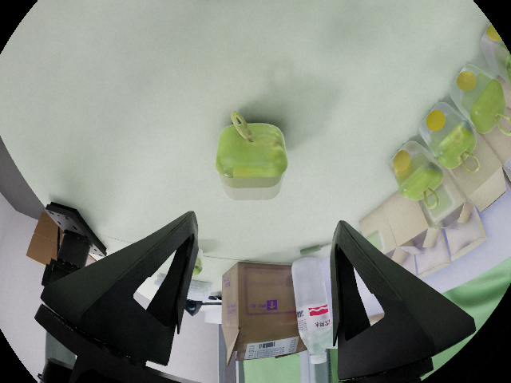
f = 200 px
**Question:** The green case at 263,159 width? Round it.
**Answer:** about 5 centimetres

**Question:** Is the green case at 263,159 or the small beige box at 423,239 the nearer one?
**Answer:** the green case

